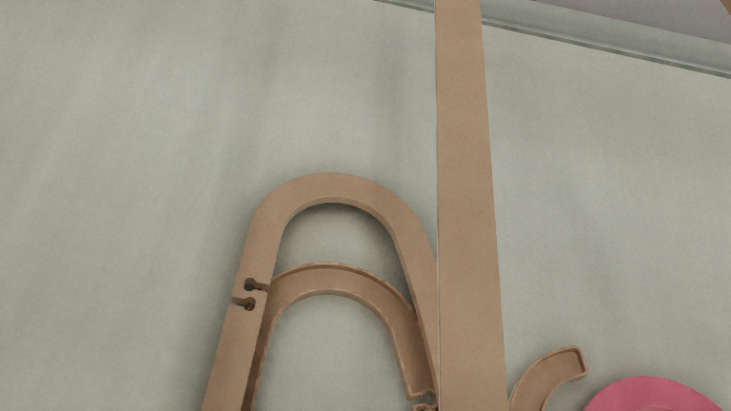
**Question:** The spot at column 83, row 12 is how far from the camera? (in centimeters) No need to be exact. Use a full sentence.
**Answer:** Relative to the camera, the spot at column 83, row 12 sits at a depth of 41 centimeters.

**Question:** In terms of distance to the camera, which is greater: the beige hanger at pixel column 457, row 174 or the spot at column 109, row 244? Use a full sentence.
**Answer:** For the beige hanger at pixel column 457, row 174 versus the spot at column 109, row 244, the deeper object is the spot at column 109, row 244.

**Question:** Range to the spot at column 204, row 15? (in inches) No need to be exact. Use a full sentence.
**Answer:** The spot at column 204, row 15 appears at a camera distance of 17 inches.

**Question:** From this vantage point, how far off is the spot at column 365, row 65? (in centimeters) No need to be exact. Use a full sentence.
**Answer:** In this image, the depth of the spot at column 365, row 65 is roughly 43 centimeters.

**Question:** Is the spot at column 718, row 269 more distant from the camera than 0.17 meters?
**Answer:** Yep

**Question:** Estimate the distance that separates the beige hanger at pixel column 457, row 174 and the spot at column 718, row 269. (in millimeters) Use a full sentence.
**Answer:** The estimated distance from the spot at column 718, row 269 to the beige hanger at pixel column 457, row 174 is 239 millimeters.

